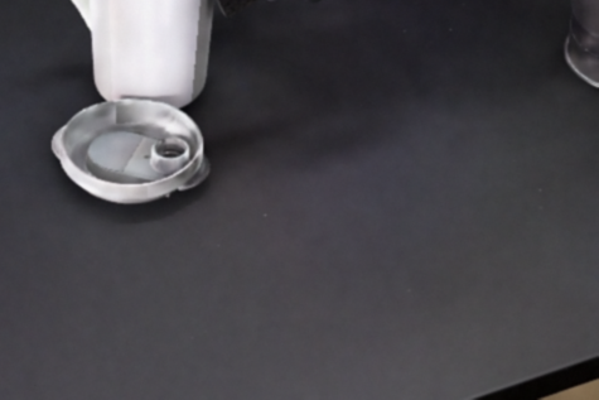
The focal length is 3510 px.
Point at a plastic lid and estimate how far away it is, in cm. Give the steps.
Location: (111, 148)
Endpoints: (63, 168), (200, 132)
Apparent span = sqrt((200 - 63)^2 + (168 - 132)^2) = 142 px
True span ≈ 8.9 cm
Distance from the camera = focal length * true span / apparent span = 3510 * 8.9 / 142 = 220.0 cm
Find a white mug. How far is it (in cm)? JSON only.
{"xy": [160, 52], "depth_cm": 215.6}
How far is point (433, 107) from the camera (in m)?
2.198
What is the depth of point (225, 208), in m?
2.119
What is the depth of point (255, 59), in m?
2.235
